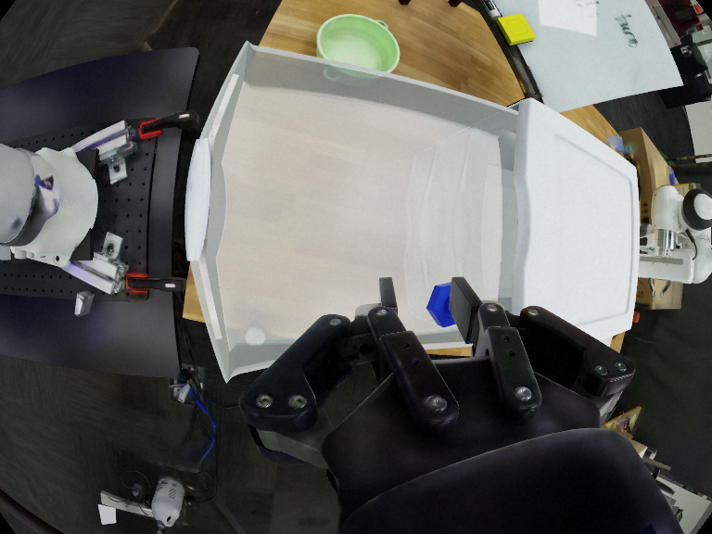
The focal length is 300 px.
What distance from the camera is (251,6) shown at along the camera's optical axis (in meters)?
1.008

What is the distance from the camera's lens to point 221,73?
1.017 metres

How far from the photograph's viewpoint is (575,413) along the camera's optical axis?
0.063 meters

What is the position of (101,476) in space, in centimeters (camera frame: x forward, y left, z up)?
(91.1, 140.4, -115.8)

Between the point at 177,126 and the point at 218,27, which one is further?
the point at 218,27

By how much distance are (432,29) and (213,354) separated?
52.45 inches

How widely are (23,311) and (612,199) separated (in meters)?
1.015

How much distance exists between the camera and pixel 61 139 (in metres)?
0.314

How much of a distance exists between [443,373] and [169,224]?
0.468 metres

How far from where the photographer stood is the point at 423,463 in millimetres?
59

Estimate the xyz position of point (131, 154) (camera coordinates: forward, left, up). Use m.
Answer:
(0.368, 0.370, 0.185)

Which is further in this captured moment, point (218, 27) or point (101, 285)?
point (218, 27)

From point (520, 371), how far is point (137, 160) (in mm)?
542

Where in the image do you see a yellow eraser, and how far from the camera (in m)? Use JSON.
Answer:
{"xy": [524, 33], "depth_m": 0.321}

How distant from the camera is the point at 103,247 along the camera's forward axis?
1.174 feet

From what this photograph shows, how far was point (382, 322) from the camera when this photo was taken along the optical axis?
11.5 cm

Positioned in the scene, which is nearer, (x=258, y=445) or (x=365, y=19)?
(x=258, y=445)

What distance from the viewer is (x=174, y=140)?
0.399 m
